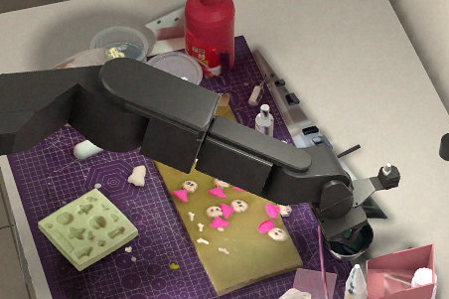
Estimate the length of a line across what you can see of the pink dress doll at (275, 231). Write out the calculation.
True size: about 4.8 cm
Opposite edges: (260, 224), (288, 237)
Size in pixels = sqrt((288 - 260)^2 + (237 - 224)^2) = 31 px
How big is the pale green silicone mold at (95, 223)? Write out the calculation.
True size: about 11.5 cm
Opposite edges: (57, 248), (119, 209)
Size in pixels = sqrt((119 - 57)^2 + (248 - 209)^2) = 73 px
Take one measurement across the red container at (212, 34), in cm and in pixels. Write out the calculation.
True size: about 8.2 cm
Opposite edges: (184, 39), (234, 39)
Size in pixels = 234 - 184 = 50 px
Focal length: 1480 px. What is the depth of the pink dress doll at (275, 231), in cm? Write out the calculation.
Depth = focal length * true size / size in pixels = 1480 * 4.8 / 31 = 229.2 cm
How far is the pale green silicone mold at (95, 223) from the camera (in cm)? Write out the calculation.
Depth = focal length * true size / size in pixels = 1480 * 11.5 / 73 = 233.2 cm
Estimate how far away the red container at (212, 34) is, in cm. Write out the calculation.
Depth = focal length * true size / size in pixels = 1480 * 8.2 / 50 = 242.7 cm
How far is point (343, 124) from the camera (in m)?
2.453
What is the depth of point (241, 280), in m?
2.232
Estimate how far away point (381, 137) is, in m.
2.440
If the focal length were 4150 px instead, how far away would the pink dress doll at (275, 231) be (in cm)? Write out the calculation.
Depth = focal length * true size / size in pixels = 4150 * 4.8 / 31 = 642.6 cm
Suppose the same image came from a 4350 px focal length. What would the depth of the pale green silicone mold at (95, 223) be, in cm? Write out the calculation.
Depth = focal length * true size / size in pixels = 4350 * 11.5 / 73 = 685.3 cm
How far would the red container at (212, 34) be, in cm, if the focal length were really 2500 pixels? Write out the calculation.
Depth = focal length * true size / size in pixels = 2500 * 8.2 / 50 = 410.0 cm
